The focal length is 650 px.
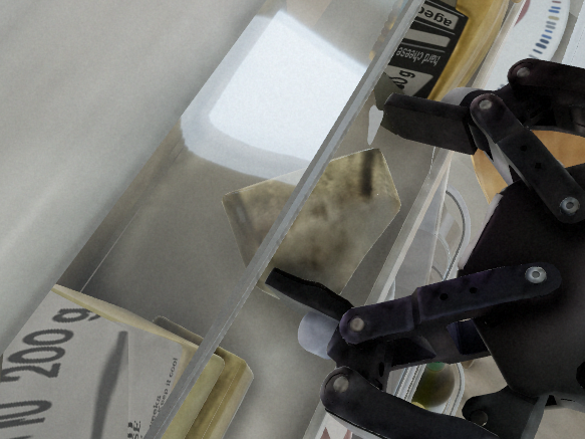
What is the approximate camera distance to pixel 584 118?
22.4 centimetres

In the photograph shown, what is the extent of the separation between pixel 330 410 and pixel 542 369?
6.1cm

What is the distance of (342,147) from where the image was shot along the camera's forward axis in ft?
0.957

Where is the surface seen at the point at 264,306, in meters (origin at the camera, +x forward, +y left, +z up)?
(0.261, 0.010, -0.034)

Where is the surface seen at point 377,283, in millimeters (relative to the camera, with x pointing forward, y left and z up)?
(247, -33, -24)

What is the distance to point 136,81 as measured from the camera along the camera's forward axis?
0.437 feet

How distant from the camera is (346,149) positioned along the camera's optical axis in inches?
11.46

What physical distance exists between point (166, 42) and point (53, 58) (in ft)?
0.072

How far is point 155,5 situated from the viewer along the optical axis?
138mm

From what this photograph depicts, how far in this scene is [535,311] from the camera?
182 mm

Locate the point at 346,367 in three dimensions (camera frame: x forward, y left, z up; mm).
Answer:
(197, -17, -44)

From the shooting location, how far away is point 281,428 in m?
0.239

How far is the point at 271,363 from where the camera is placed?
0.250 meters

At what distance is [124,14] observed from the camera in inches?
5.35
